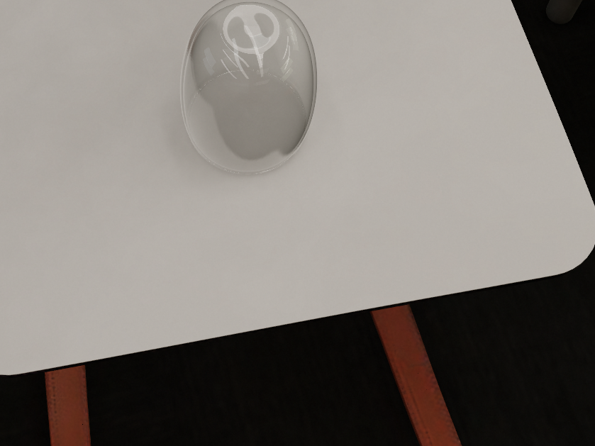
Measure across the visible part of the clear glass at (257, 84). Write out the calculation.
True size ≈ 8.5 cm
Edge pixels: (180, 84), (317, 84)
Apparent size = 317 − 180 = 137 px
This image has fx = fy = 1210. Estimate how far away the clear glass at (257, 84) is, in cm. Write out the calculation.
Distance from the camera = focal length × true size / apparent size = 1210 × 8.5 / 137 = 75.1 cm
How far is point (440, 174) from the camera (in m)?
0.798
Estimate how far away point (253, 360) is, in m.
1.378
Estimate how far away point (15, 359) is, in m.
0.735
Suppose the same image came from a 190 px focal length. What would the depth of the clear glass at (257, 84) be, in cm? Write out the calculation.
Distance from the camera = focal length × true size / apparent size = 190 × 8.5 / 137 = 11.8 cm
